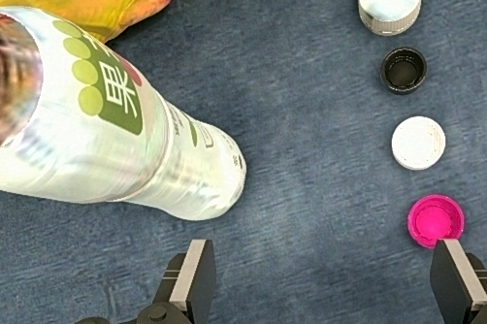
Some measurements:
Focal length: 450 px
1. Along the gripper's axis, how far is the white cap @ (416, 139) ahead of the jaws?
13.0 centimetres
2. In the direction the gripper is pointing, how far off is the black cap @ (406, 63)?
16.1 centimetres
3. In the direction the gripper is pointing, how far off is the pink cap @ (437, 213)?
10.0 centimetres
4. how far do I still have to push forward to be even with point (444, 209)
10.0 centimetres
